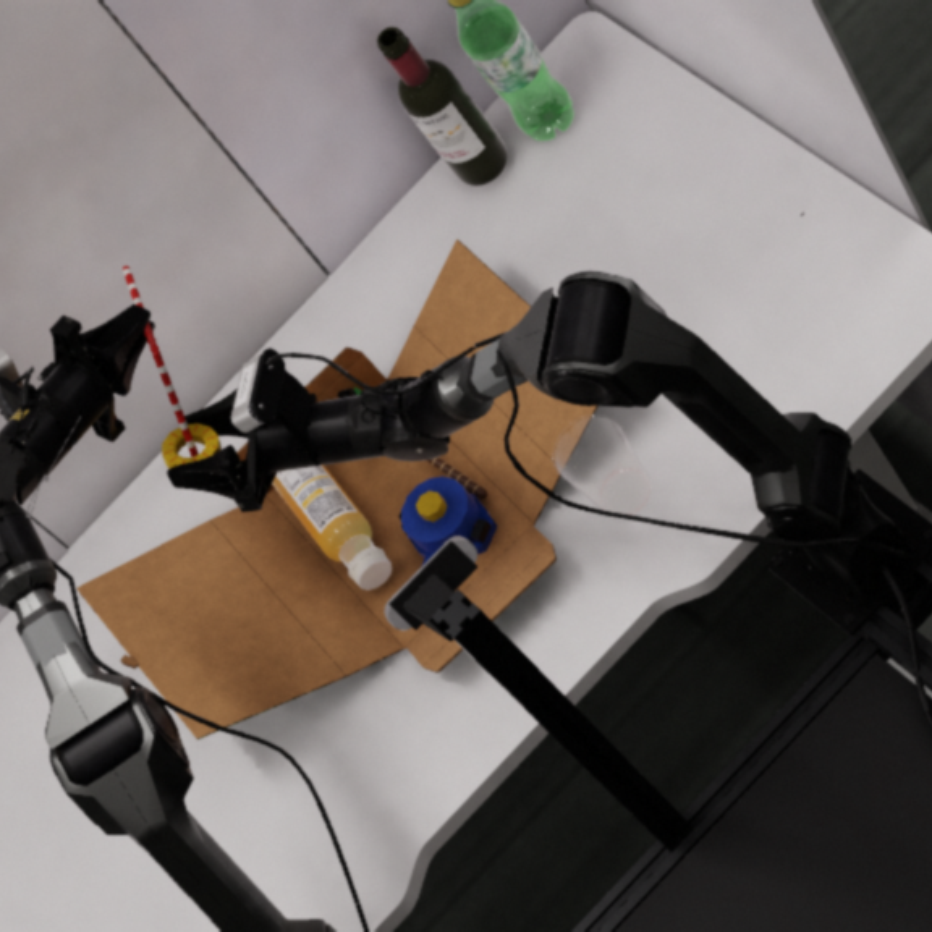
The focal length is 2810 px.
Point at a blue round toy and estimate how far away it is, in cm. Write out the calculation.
Location: (445, 512)
Edges: (414, 540), (465, 488)
Apparent size = sqrt((465 - 414)**2 + (540 - 488)**2) = 73 px
Actual size ~ 7.1 cm
Distance = focal length * actual size / apparent size = 2810 * 7.1 / 73 = 273.3 cm
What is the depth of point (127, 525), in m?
2.960
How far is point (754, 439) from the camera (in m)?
2.345
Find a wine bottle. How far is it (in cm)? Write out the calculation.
Location: (461, 133)
Edges: (414, 122), (462, 87)
Apparent size = sqrt((462 - 414)**2 + (122 - 87)**2) = 59 px
Actual size ~ 6.0 cm
Distance = focal length * actual size / apparent size = 2810 * 6.0 / 59 = 285.8 cm
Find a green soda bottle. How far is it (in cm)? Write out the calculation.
Location: (505, 38)
Edges: (486, 80), (535, 47)
Apparent size = sqrt((535 - 486)**2 + (80 - 47)**2) = 59 px
Actual size ~ 5.9 cm
Distance = focal length * actual size / apparent size = 2810 * 5.9 / 59 = 281.0 cm
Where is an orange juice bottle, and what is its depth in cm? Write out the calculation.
Location: (343, 541)
Edges: (307, 531), (349, 498)
Apparent size = sqrt((349 - 307)**2 + (531 - 498)**2) = 53 px
Actual size ~ 5.2 cm
Distance = focal length * actual size / apparent size = 2810 * 5.2 / 53 = 275.7 cm
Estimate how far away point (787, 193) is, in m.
2.773
